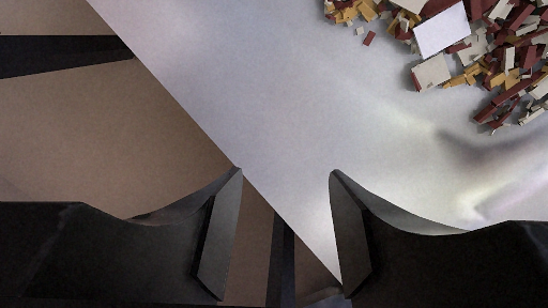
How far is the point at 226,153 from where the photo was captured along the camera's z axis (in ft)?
0.835

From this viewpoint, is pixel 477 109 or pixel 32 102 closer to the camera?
pixel 477 109

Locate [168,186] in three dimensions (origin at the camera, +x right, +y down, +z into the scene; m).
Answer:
(-0.360, 0.111, 0.863)

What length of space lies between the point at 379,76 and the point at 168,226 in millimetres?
207

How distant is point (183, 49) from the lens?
21.5cm

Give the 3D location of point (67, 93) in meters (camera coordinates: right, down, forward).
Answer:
(-0.606, -0.178, 0.744)

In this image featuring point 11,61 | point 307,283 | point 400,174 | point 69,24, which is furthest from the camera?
point 307,283

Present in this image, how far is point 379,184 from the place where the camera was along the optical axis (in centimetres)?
25.8

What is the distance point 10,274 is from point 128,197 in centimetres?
100.0

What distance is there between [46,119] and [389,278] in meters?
1.035

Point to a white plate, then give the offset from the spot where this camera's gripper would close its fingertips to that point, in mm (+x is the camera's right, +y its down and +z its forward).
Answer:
(427, 40), offset (107, -91, 42)

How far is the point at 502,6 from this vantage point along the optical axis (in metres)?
0.169

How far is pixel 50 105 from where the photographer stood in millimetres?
763

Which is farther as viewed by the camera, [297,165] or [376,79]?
[297,165]

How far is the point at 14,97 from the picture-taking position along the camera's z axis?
2.495 ft

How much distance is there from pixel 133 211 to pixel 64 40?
63.0 cm

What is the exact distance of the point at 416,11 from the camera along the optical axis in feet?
0.585

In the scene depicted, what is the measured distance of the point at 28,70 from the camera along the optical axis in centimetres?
40.5
